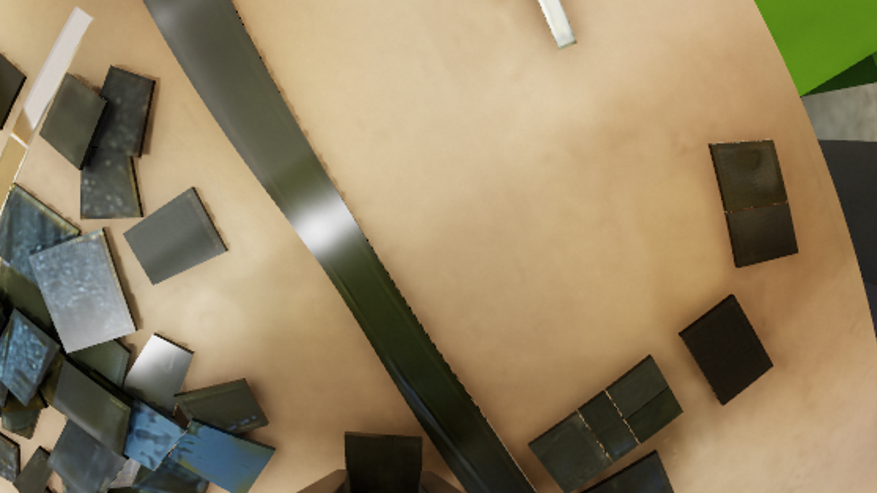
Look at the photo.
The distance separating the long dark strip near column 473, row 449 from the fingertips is 3.4 centimetres.
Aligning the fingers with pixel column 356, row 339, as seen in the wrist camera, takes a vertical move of 3.9 centimetres up.
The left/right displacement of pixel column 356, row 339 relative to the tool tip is 1.1 centimetres left.
